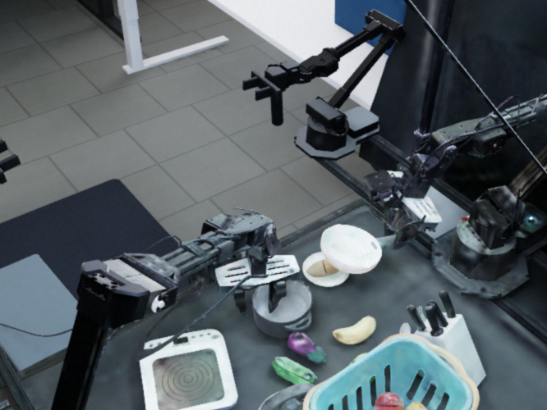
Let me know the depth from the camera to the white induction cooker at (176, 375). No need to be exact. About 4 feet
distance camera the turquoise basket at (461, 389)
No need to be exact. About 4 feet
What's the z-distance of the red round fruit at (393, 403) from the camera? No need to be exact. About 4 feet
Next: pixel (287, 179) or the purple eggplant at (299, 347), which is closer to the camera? The purple eggplant at (299, 347)
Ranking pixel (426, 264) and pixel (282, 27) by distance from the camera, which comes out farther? Pixel (282, 27)
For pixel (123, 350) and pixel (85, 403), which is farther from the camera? Pixel (123, 350)
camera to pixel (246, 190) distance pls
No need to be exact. About 9 feet
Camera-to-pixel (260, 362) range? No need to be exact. About 4 feet
